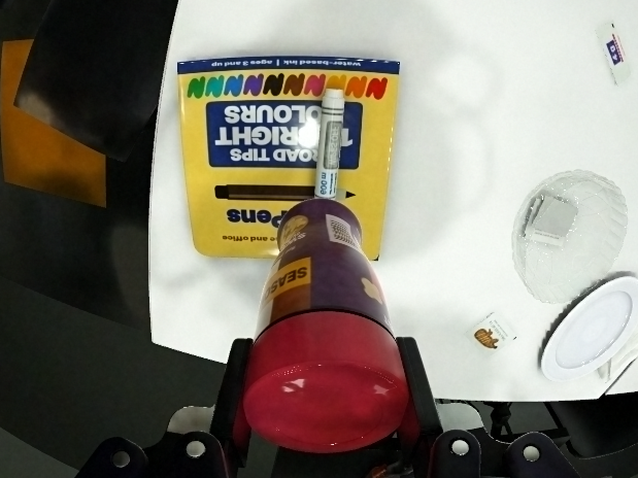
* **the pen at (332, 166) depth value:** 9.2 inches
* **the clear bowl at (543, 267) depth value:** 11.4 inches
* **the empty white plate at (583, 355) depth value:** 14.8 inches
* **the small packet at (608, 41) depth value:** 7.6 inches
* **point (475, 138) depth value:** 9.9 inches
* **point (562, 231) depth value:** 10.9 inches
